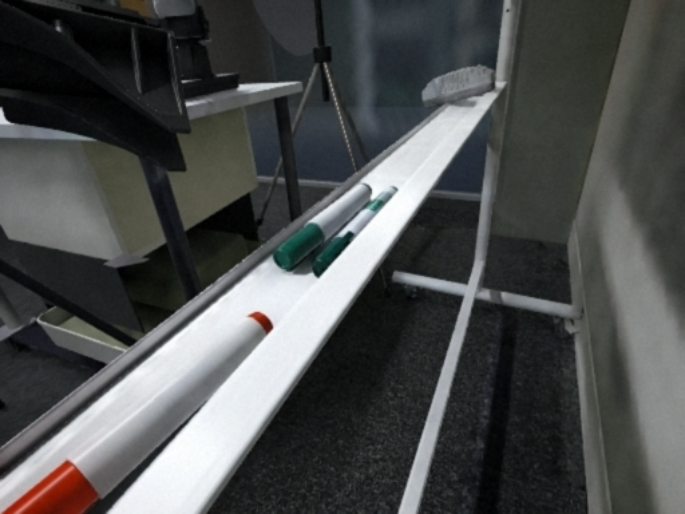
**Measure the marker @ 197,379 to point 114,367, straight line. I need it in cm.**
About 5.3cm.

**What's the camera depth reading for the marker @ 197,379 in cm?**
I'd estimate 15.7cm.

**Which of point 167,304 or point 114,367 is the shorter distance from the camera?**
It looks like point 114,367 is nearer.

**Who's closer to the camera, point 126,383 or point 356,320?**
Closer: point 126,383

**which of point 34,341 and point 456,97 does the camera see from farther away**
Point 34,341 is more distant.

**Point 435,213 from point 167,304, distance in cm?**
My estimate is 135.3cm.

**What's the distance from my viewpoint to point 435,213 in cm?**
It's roughly 190.1cm from the lens.

**What distance separates point 126,383 from point 356,320 in cm?**
Somewhere around 107.0cm.

